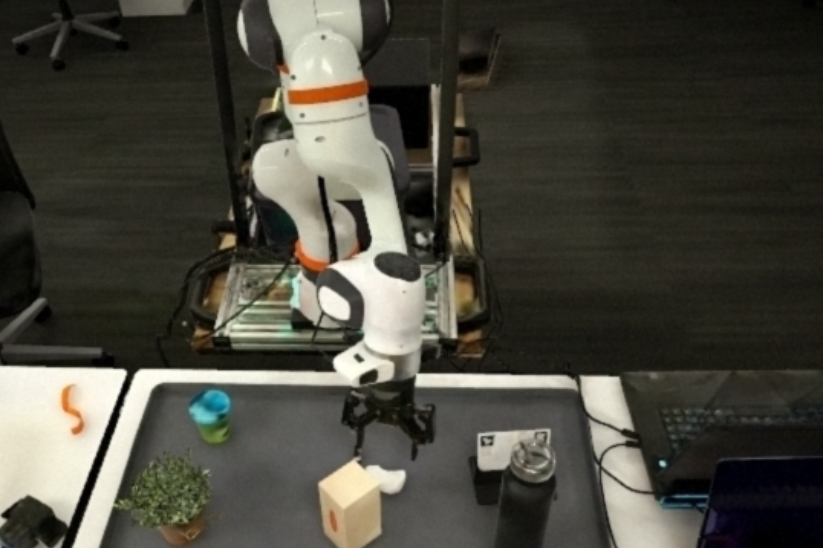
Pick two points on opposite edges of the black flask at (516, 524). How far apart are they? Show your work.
Actual size: about 7.0 cm
Edges: (495, 520), (545, 531)
Size in the image = sqrt((545 - 495)^2 + (531 - 520)^2) = 51 px
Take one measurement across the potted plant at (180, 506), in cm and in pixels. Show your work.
Actual size: about 12.4 cm
Edges: (145, 471), (203, 529)
Size in the image = sqrt((203 - 145)^2 + (529 - 471)^2) = 82 px
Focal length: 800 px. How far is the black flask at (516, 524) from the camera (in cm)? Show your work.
Distance from the camera = focal length * actual size / size in the image = 800 * 7.0 / 51 = 109.8 cm
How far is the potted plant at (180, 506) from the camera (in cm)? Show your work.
Distance from the camera = focal length * actual size / size in the image = 800 * 12.4 / 82 = 121.0 cm
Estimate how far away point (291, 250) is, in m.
1.822
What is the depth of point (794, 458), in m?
1.041
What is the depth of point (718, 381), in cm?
145.7
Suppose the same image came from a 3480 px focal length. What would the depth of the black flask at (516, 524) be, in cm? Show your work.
Distance from the camera = focal length * actual size / size in the image = 3480 * 7.0 / 51 = 477.6 cm
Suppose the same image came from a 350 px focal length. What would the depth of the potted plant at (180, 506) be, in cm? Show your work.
Distance from the camera = focal length * actual size / size in the image = 350 * 12.4 / 82 = 52.9 cm
